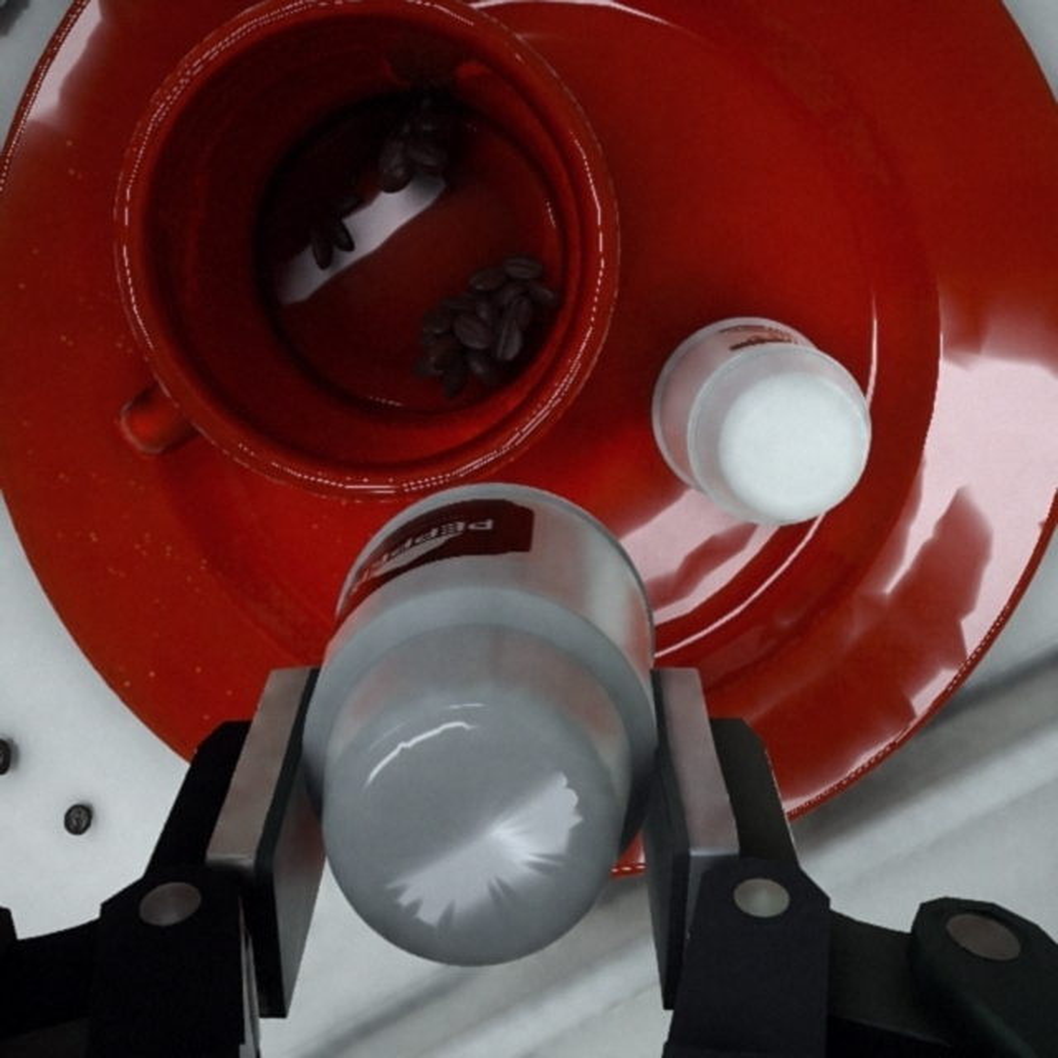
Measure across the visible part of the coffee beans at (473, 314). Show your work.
Physical span ~ 2.2 cm
Opposite edges: (446, 294), (519, 350)
Apparent span = sqrt((519 - 446)**2 + (350 - 294)**2) = 92 px
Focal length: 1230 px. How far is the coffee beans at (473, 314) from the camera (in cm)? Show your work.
Distance = focal length * physical span / apparent span = 1230 * 2.2 / 92 = 29.4 cm
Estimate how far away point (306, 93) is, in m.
0.262
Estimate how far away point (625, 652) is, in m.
0.134
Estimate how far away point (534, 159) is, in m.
0.292
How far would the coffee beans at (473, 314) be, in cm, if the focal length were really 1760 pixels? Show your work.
Distance = focal length * physical span / apparent span = 1760 * 2.2 / 92 = 42.1 cm
